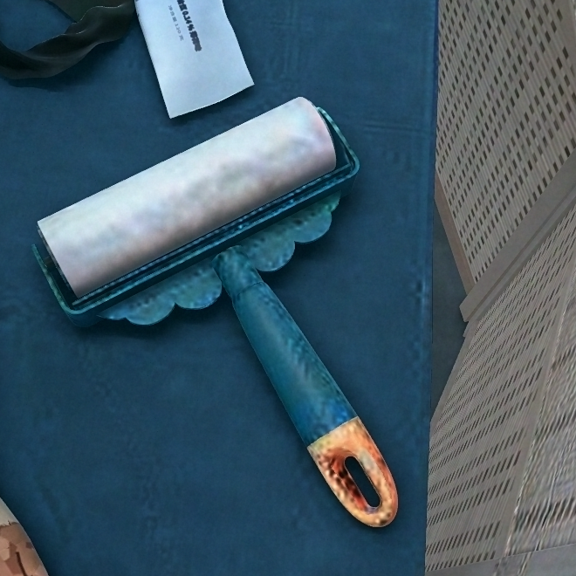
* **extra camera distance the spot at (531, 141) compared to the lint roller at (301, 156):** 458 millimetres
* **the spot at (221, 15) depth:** 513 millimetres
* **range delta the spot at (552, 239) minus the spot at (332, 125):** 395 millimetres
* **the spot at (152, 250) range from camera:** 445 millimetres
